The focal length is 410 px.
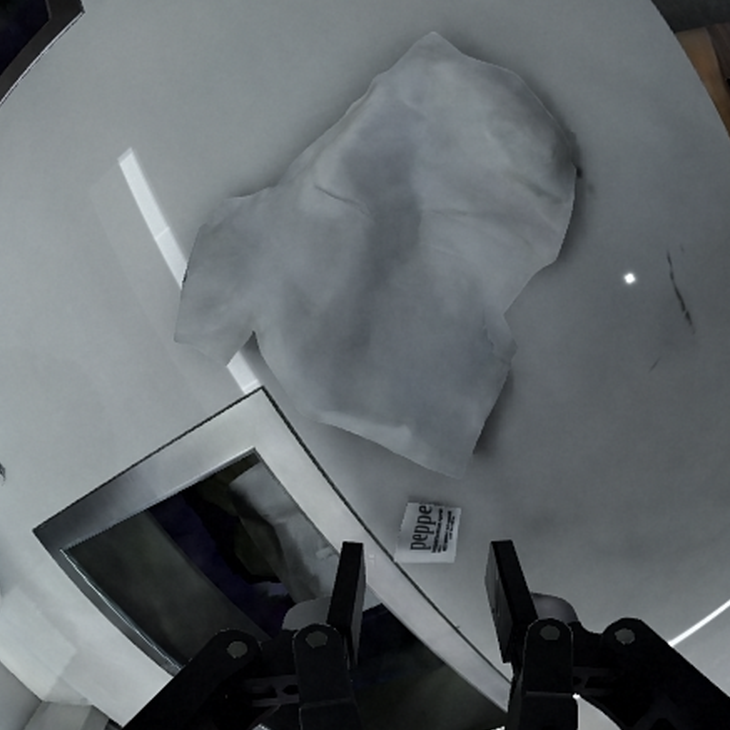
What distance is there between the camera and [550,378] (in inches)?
5.05

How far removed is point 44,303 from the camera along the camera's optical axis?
136 mm

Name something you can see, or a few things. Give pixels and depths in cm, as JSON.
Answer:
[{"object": "small white packet", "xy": [420, 545], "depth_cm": 14.6}, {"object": "crumpled sheet", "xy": [441, 228], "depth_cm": 11.8}]

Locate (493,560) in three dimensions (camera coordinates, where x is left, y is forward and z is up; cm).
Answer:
(-3.9, 11.6, -6.2)

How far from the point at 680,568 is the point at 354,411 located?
0.624 ft

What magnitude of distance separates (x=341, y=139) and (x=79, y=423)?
15.3 cm

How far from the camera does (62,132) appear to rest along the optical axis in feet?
0.385

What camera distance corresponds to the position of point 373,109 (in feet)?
0.313

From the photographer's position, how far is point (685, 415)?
0.128m

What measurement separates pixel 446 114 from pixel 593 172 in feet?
0.181

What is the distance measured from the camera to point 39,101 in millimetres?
114

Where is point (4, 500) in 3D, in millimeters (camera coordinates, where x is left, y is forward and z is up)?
(215, 171, -84)

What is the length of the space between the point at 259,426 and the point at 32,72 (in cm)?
19.1

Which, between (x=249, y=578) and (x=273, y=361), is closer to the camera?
(x=273, y=361)

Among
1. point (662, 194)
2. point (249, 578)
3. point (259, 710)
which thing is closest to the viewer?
point (259, 710)

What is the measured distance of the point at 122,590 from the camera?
19.4cm

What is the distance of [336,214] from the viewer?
10.6 centimetres

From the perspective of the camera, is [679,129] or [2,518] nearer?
[679,129]
